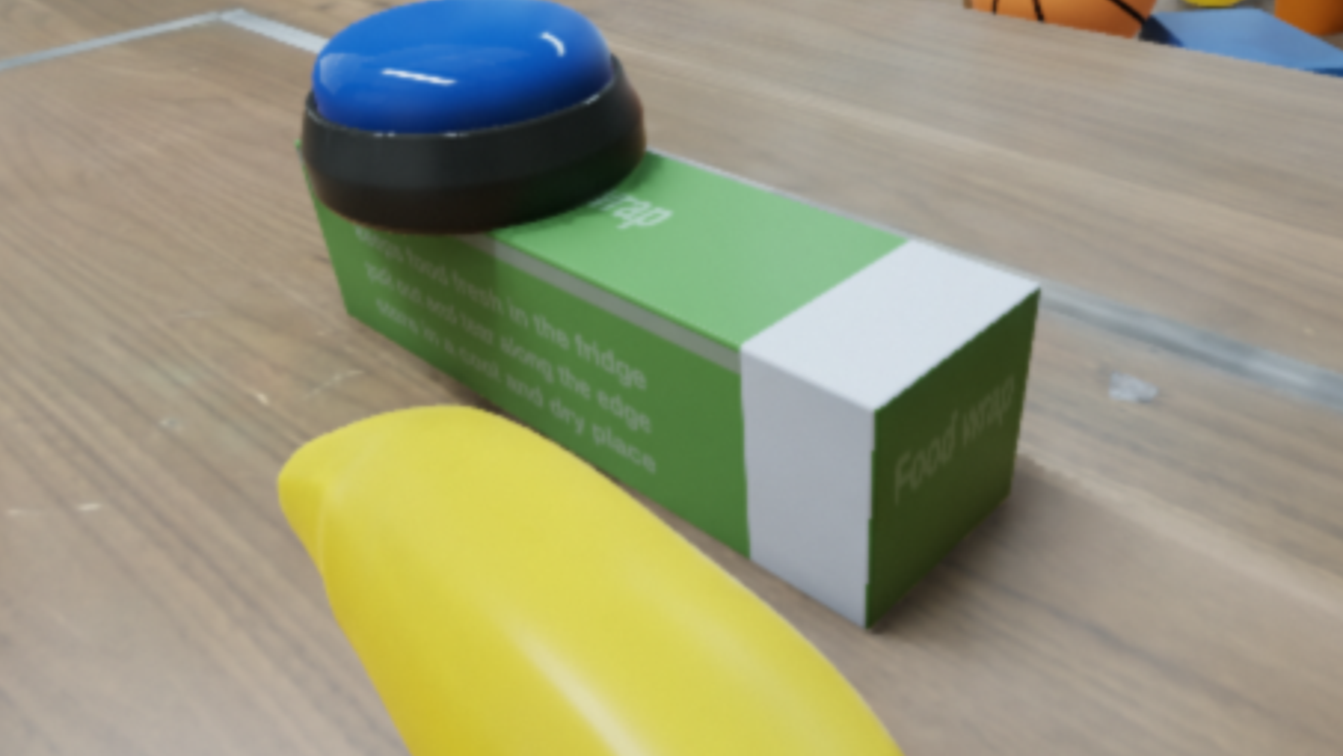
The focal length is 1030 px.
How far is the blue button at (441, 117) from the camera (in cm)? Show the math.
Real span ~ 8.4 cm
Endpoints: (299, 133), (640, 95)
Span in pixels = sqrt((640 - 299)**2 + (133 - 95)**2) = 343 px
Distance from the camera = focal length * real span / span in pixels = 1030 * 8.4 / 343 = 25.2 cm
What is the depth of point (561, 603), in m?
0.10
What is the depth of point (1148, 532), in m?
0.24
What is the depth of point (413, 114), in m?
0.23
